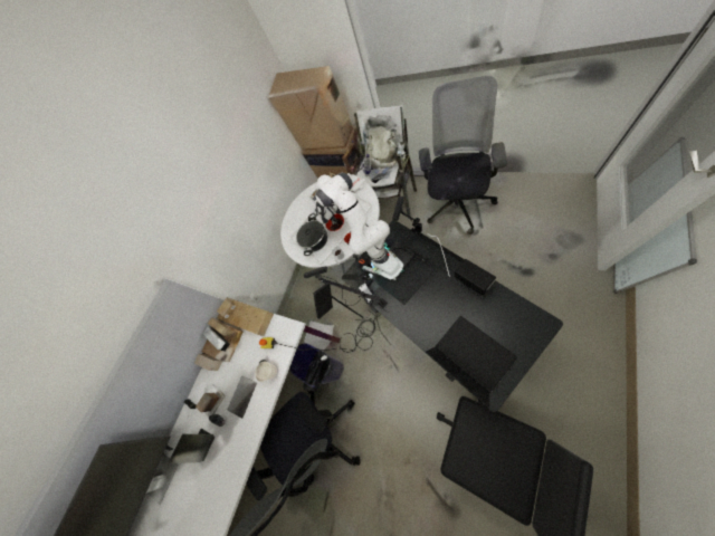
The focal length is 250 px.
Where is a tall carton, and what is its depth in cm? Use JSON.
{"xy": [302, 93], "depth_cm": 197.0}
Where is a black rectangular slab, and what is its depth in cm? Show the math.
Location: (483, 460)
Edge pixels: (435, 417), (587, 513)
Apparent size = sqrt((587 - 435)^2 + (513 - 417)^2) = 180 px
Real size ≈ 97.7 cm
Depth = focal length * real size / apparent size = 250 * 97.7 / 180 = 135.7 cm
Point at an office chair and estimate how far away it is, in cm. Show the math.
Location: (461, 118)
Edge pixels: (453, 81), (472, 234)
Apparent size = sqrt((472 - 453)^2 + (234 - 81)^2) = 154 px
Real size ≈ 125.2 cm
Depth = focal length * real size / apparent size = 250 * 125.2 / 154 = 203.2 cm
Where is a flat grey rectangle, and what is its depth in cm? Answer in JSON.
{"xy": [244, 392], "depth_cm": 170.2}
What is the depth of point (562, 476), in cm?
108.4
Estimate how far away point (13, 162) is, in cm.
104.2
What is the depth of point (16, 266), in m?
1.094
